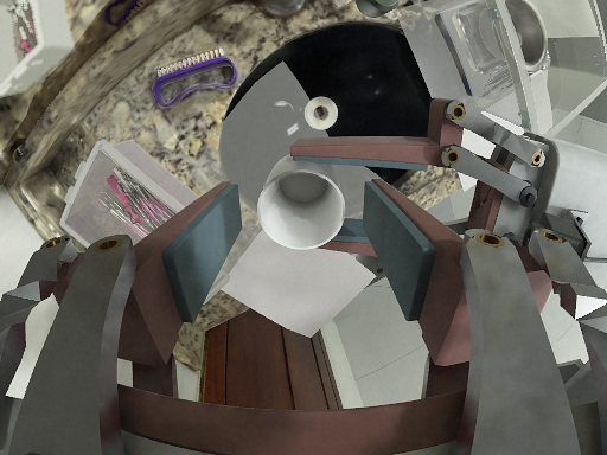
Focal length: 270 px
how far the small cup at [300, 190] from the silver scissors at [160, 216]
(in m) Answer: Just about 0.265 metres.
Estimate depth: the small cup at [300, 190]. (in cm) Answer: Roughly 15.2 centimetres from the viewpoint.
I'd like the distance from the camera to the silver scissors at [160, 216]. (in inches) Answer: I'd say 13.1 inches.
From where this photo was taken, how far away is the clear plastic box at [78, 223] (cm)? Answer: Somewhere near 26.3 centimetres.
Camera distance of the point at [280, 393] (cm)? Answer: The point at [280, 393] sits about 60.2 centimetres away.
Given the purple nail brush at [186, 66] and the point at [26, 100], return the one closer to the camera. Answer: That's the point at [26, 100].
